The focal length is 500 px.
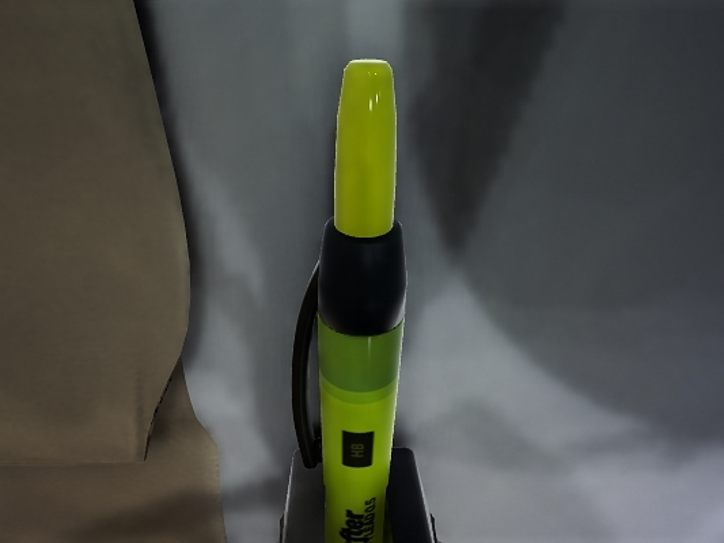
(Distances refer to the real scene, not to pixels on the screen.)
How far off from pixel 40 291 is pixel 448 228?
0.065 meters

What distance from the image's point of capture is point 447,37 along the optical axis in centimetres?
6.9

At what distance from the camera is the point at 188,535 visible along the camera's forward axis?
11.9cm

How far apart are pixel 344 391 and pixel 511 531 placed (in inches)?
3.24

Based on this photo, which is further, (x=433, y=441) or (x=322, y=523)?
(x=433, y=441)

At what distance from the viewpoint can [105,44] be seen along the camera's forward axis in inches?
2.37

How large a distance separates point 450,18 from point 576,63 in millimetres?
19

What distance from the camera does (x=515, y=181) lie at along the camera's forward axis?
81 mm

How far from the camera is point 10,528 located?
0.105 m

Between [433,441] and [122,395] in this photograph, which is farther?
[433,441]

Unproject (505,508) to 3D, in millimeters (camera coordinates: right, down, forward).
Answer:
(35, 58, 124)

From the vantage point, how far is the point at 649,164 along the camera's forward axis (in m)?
0.080

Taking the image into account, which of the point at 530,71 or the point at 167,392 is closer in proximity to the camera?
the point at 530,71

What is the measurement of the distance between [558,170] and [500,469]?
0.233ft

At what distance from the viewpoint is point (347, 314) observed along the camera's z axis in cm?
6.7

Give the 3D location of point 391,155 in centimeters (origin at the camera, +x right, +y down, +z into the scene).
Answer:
(0.4, -1.4, 6.0)

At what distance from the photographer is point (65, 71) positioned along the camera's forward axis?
61 mm
